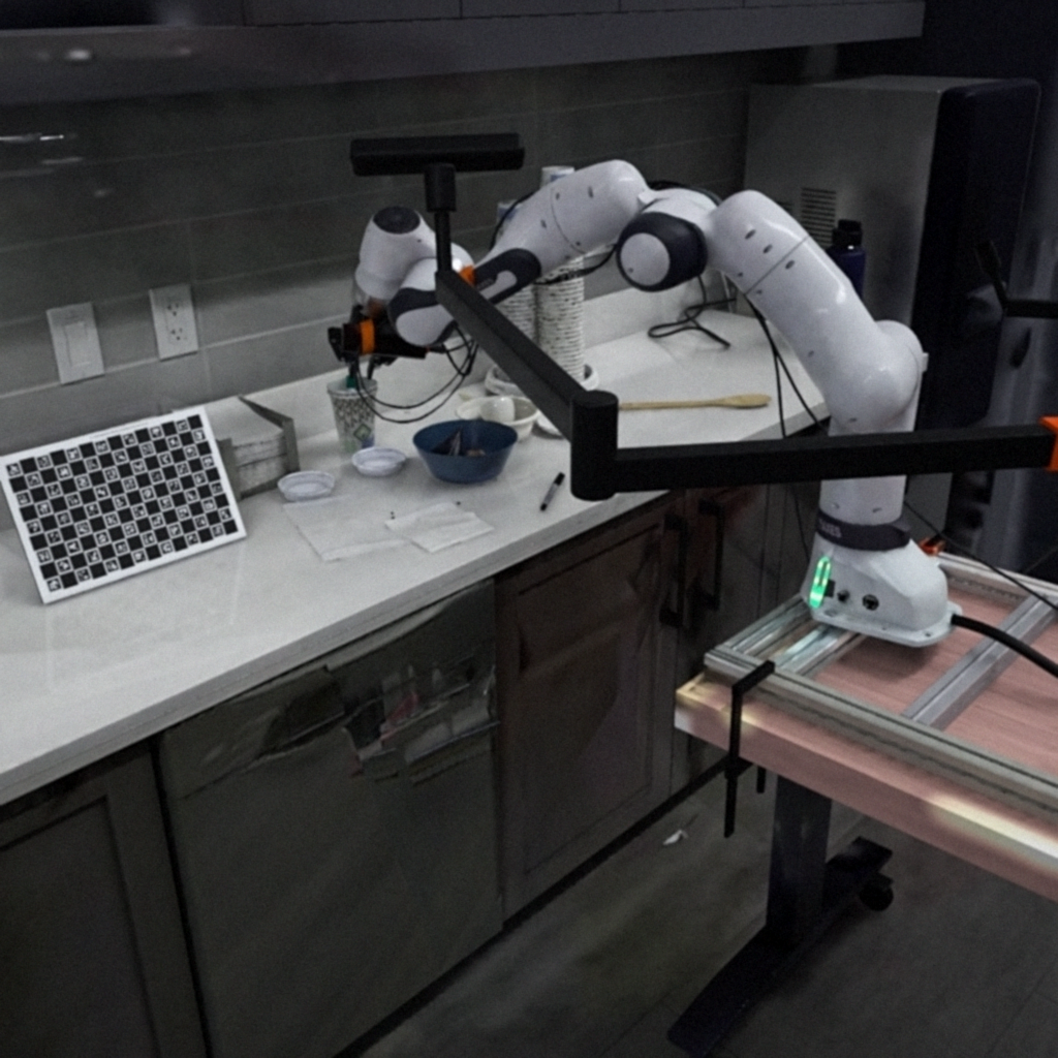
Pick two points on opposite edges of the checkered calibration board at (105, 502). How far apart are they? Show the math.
True size ≈ 30.5 cm
Edge pixels: (17, 532), (222, 463)
Size in pixels = √((222 − 17)² + (532 − 463)²) = 216 px
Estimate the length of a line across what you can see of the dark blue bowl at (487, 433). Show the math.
True size ≈ 15.4 cm
Edge pixels: (417, 452), (511, 452)
Size in pixels = 511 − 417 = 94 px
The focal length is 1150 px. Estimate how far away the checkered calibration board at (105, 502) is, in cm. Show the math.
Depth = focal length × true size ÷ size in pixels = 1150 × 30.5 ÷ 216 = 162.4 cm
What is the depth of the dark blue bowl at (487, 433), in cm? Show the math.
Depth = focal length × true size ÷ size in pixels = 1150 × 15.4 ÷ 94 = 188.4 cm
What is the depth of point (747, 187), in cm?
275.3
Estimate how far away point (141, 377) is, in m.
1.872
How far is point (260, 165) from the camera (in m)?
1.916
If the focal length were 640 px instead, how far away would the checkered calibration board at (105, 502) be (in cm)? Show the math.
Depth = focal length × true size ÷ size in pixels = 640 × 30.5 ÷ 216 = 90.4 cm
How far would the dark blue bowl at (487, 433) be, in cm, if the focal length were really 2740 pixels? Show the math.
Depth = focal length × true size ÷ size in pixels = 2740 × 15.4 ÷ 94 = 448.9 cm
